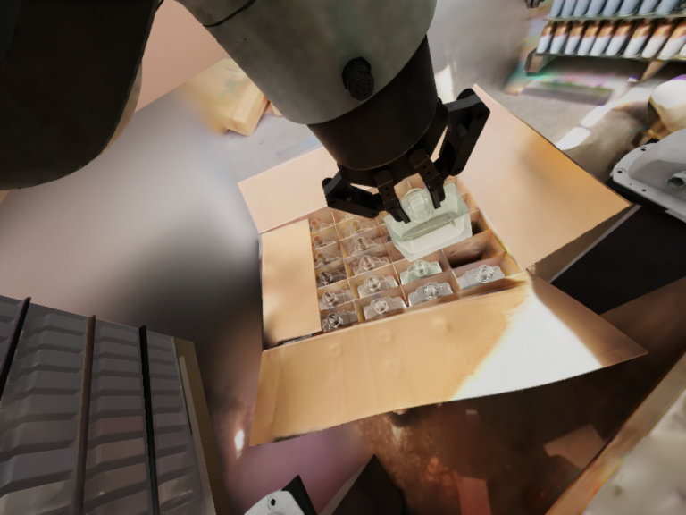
- Does the camera see pixel (203, 275) from a shorter distance than pixel (58, 15)? (yes/no)
- no
- Does the camera see pixel (437, 409) from a shorter distance than pixel (232, 12)? (yes/no)
- no
- Does the camera see pixel (658, 95) from a shorter distance than pixel (642, 269)? (yes/no)
- no
